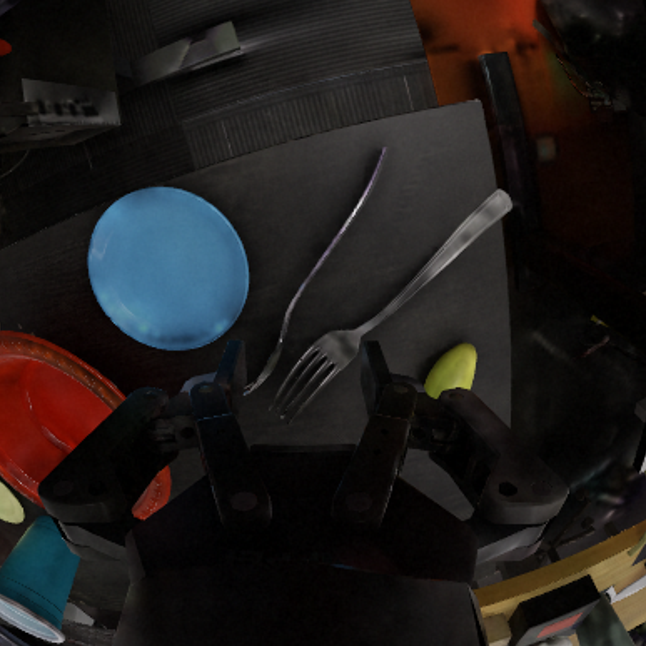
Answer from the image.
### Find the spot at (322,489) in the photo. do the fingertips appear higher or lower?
higher

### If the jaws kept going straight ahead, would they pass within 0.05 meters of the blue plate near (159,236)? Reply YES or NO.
NO

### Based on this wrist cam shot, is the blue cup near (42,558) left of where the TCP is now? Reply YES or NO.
YES

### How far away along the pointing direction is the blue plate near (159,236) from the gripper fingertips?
0.054 meters

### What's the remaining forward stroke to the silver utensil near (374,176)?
0.040 meters

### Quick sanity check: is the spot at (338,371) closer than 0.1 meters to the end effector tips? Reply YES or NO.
YES

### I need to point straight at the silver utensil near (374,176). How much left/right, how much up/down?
0.035 meters to the right, 0.078 meters up

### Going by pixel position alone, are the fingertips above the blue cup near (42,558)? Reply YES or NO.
YES

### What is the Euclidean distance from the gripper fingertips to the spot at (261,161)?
0.104 meters

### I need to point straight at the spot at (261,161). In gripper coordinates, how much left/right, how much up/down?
0.023 meters to the left, 0.085 meters up

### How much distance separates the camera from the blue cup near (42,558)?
0.274 meters

